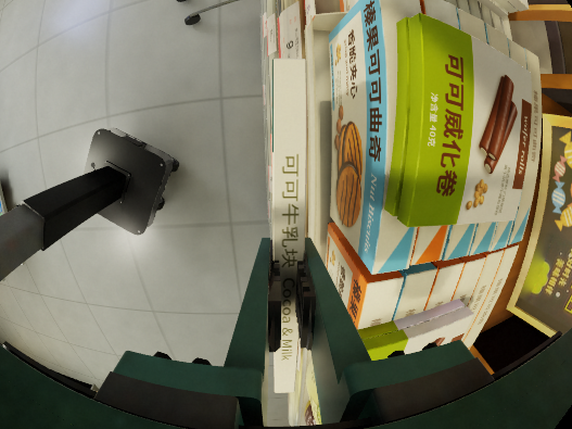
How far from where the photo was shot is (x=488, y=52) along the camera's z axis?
7.7 cm

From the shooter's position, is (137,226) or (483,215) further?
(137,226)

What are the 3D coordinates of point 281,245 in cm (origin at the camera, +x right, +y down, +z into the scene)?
(-0.2, 1.1, 8.8)

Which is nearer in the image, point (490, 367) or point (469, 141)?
point (469, 141)

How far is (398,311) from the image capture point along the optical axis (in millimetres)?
153

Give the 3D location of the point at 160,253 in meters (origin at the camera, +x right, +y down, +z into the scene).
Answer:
(-0.914, 0.292, 1.614)

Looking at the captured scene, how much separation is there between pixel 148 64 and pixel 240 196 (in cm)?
105.6

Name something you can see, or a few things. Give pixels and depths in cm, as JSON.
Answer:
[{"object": "biscuit box", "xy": [375, 101], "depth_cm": 11.5}]

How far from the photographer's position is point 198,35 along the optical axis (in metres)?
1.135

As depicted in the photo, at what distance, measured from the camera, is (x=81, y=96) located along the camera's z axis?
1138 millimetres

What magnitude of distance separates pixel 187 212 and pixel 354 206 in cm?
153.2

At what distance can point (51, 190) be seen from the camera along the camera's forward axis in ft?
1.943

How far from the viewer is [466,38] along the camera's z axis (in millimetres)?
74

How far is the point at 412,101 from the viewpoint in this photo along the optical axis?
3.62 inches

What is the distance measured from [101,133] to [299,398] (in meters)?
1.345

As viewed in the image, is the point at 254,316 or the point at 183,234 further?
the point at 183,234

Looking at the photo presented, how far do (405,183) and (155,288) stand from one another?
2044 mm

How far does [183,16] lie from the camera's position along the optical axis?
107.1cm
